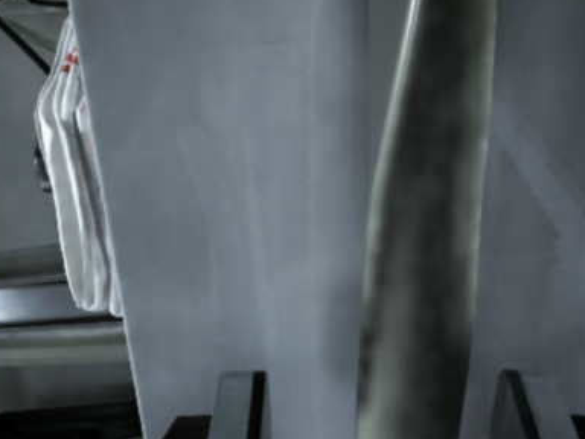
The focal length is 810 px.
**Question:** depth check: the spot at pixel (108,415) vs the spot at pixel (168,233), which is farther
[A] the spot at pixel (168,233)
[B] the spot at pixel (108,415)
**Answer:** [B] the spot at pixel (108,415)

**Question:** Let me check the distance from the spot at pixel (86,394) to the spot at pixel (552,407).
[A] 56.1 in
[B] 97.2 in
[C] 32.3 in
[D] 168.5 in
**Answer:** [A] 56.1 in

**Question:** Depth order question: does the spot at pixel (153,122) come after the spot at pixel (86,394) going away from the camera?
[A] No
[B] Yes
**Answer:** [A] No

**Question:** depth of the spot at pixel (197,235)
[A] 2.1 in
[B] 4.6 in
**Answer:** [B] 4.6 in

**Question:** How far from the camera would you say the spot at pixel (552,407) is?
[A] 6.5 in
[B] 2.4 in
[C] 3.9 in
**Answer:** [C] 3.9 in

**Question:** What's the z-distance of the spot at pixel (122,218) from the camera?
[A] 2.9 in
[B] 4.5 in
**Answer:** [B] 4.5 in

